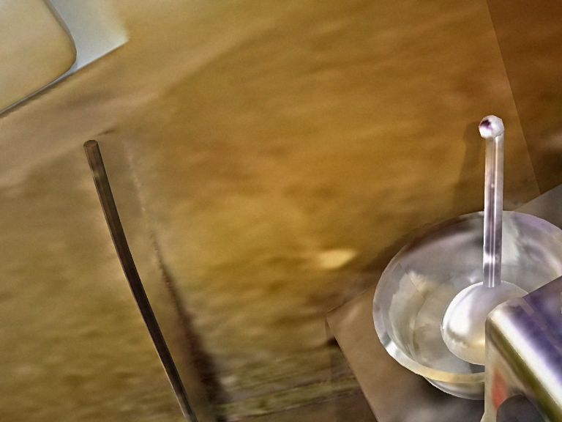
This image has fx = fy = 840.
<question>Which is closest to the camera between the point at (254,109) and the point at (345,365)?</question>
<answer>the point at (254,109)</answer>
<question>Which of the two, the point at (88,346) or the point at (533,395), is further from the camera?</question>
<answer>the point at (88,346)</answer>
<question>Would you say the steel ladle located at (467,313) lies more than 40 in from where the camera is? True or false?</question>
<answer>false</answer>
<question>camera to the point at (225,103) distance pls
I need it in inches.</question>
<answer>19.0 in</answer>
<question>What is the direct line distance between the point at (225,103) and the steel ladle located at (467,313), in inches?</question>
<answer>7.5 in</answer>
<question>Judge whether the point at (457,171) lies more than 10 in away from the camera. True or false?</question>
<answer>true</answer>
<question>What's the depth to the point at (233,175), in inches?</question>
<answer>20.2 in</answer>
